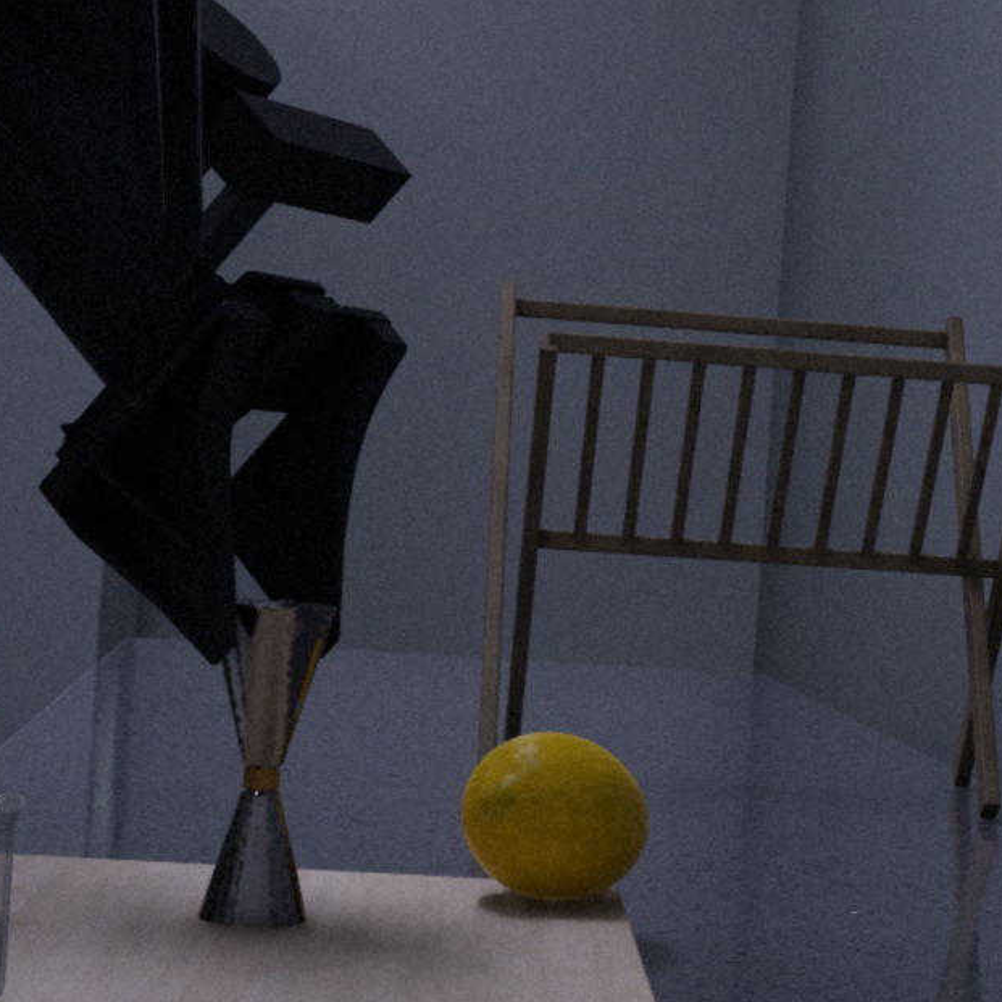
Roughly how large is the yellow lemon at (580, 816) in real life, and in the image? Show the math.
True size: about 7.6 cm
Endpoints: (461, 816), (648, 816)
Apparent size = 648 - 461 = 187 px
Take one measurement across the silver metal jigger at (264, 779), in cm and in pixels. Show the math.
True size: about 11.7 cm
Endpoints: (250, 927), (282, 600)
Apparent size = sqrt((282 - 250)^2 + (927 - 600)^2) = 329 px
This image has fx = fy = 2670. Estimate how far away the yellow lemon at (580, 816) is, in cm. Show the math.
Depth = focal length * true size / apparent size = 2670 * 7.6 / 187 = 108.5 cm
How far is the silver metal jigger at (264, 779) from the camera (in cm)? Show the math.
Depth = focal length * true size / apparent size = 2670 * 11.7 / 329 = 95.0 cm
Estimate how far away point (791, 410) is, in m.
1.600
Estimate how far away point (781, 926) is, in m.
1.148
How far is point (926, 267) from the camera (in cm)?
286.6
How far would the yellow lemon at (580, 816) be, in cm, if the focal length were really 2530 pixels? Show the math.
Depth = focal length * true size / apparent size = 2530 * 7.6 / 187 = 102.8 cm
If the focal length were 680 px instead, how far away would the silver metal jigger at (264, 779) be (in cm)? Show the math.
Depth = focal length * true size / apparent size = 680 * 11.7 / 329 = 24.2 cm
